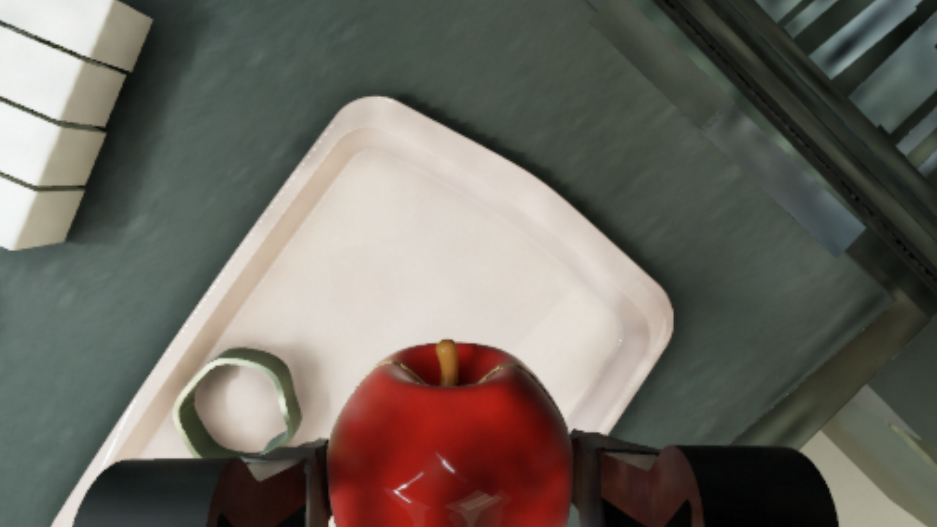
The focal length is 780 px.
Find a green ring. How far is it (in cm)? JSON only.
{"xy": [190, 427], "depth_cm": 28.6}
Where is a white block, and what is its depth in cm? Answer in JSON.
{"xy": [65, 80], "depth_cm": 25.9}
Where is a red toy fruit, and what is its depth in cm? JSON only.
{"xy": [436, 372], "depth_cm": 17.5}
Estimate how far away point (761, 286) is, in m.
0.30
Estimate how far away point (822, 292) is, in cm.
30.0
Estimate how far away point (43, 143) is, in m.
0.26
